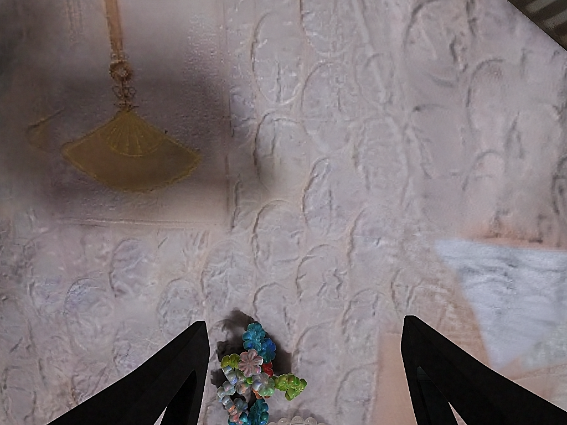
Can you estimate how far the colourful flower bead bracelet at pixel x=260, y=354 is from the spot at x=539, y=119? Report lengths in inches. 7.4 inches
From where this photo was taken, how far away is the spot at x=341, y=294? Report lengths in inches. 7.7 inches
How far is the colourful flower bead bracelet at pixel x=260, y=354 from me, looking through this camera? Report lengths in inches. 7.5 inches
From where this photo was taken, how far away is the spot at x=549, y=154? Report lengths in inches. 7.0 inches
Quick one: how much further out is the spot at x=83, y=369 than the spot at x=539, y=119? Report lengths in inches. 1.3 inches
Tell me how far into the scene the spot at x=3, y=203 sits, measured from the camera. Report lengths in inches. 7.7 inches
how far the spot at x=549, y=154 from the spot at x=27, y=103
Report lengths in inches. 10.8 inches
